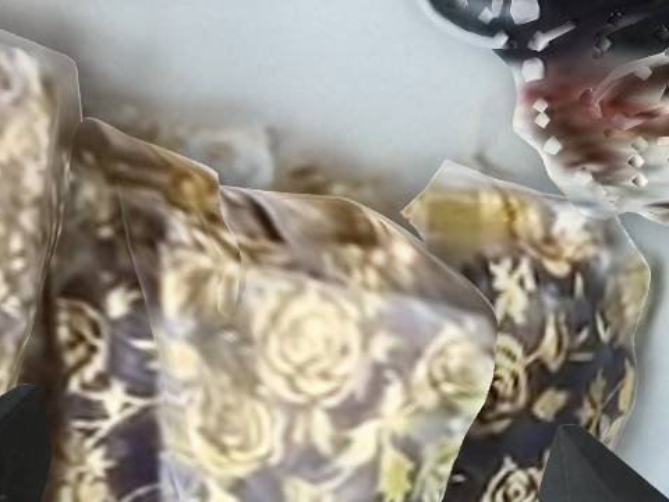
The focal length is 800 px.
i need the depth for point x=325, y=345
roughly 17.2 cm
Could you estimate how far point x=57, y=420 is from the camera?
roughly 19.6 cm
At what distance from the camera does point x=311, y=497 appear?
roughly 17.8 cm
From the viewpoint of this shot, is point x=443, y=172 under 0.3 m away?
yes
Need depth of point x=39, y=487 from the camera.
roughly 10.8 cm
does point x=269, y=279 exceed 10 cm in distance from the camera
yes
